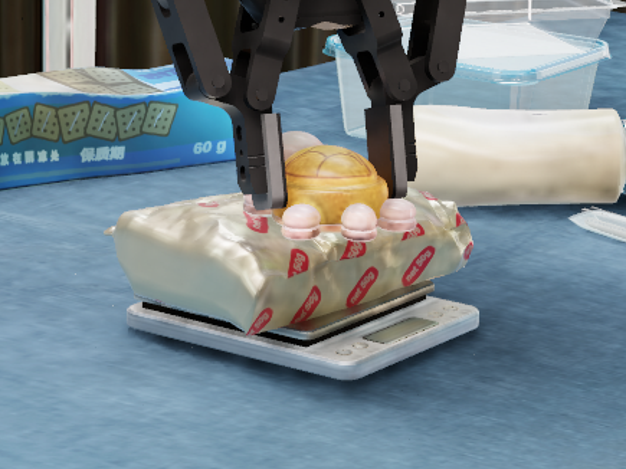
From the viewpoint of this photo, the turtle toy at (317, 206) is 1.090 m away.
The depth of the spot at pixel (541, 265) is 1.338 m.
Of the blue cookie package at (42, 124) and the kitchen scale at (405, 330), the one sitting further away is the blue cookie package.
